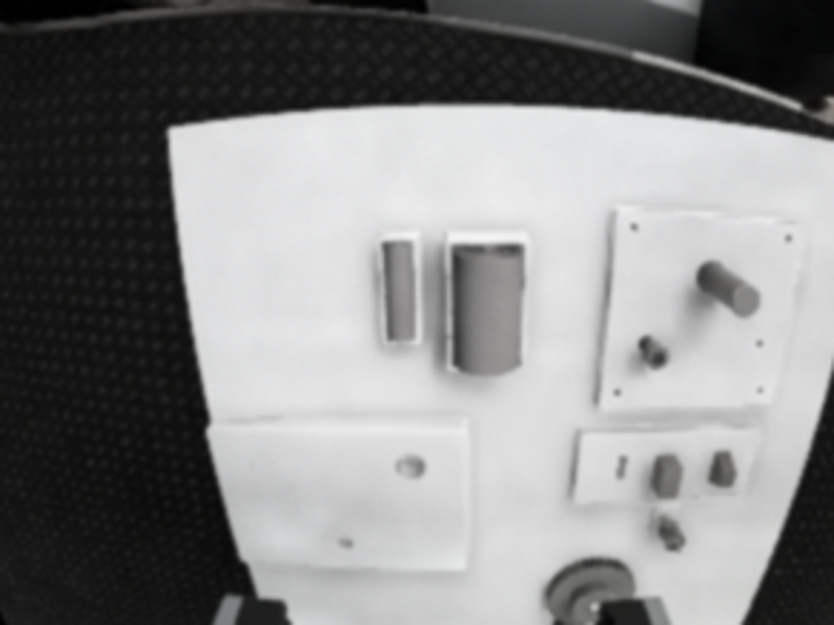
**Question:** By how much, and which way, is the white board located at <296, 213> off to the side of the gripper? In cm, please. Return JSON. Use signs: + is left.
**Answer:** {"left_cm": 7.5}

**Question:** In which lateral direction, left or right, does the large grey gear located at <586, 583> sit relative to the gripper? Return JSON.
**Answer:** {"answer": "right"}

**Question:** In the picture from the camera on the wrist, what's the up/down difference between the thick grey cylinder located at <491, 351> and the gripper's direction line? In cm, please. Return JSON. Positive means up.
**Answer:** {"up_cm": 0.6}

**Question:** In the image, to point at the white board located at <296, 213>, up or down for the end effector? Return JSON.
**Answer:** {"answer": "up"}

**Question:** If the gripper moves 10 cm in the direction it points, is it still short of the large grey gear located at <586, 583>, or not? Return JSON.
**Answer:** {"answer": true}

